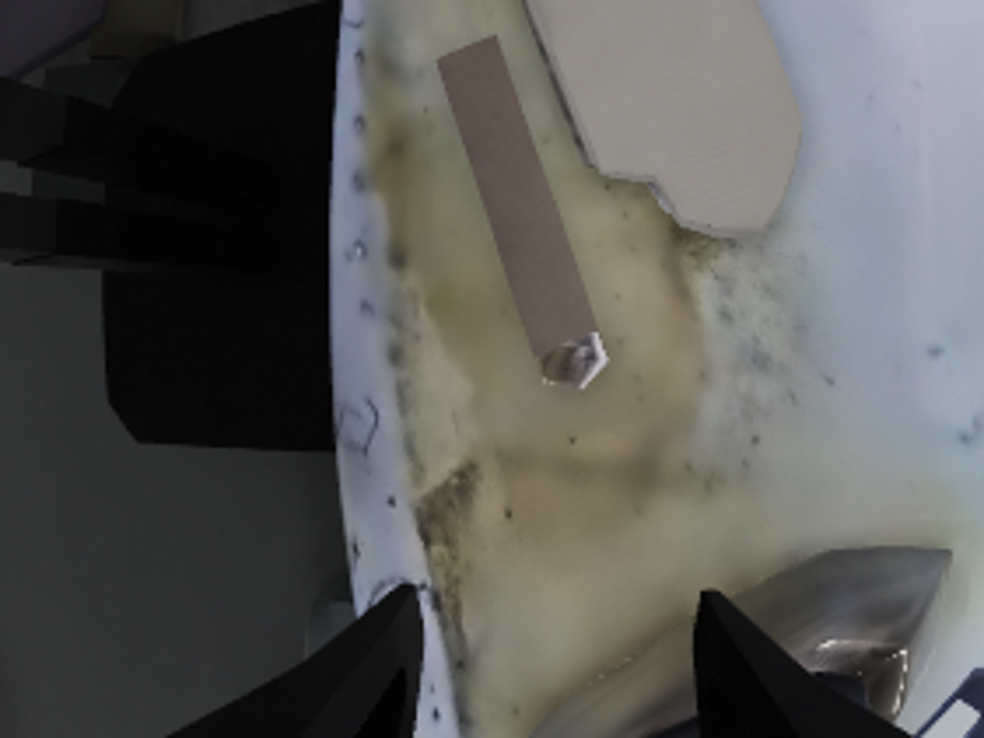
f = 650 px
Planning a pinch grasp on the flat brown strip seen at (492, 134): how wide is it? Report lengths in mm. Something like 25 mm.
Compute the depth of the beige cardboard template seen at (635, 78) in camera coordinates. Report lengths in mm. It's about 213 mm away.
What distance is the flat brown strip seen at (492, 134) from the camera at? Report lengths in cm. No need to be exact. I'd estimate 22 cm.
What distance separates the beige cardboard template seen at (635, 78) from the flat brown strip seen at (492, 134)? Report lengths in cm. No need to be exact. Approximately 6 cm.
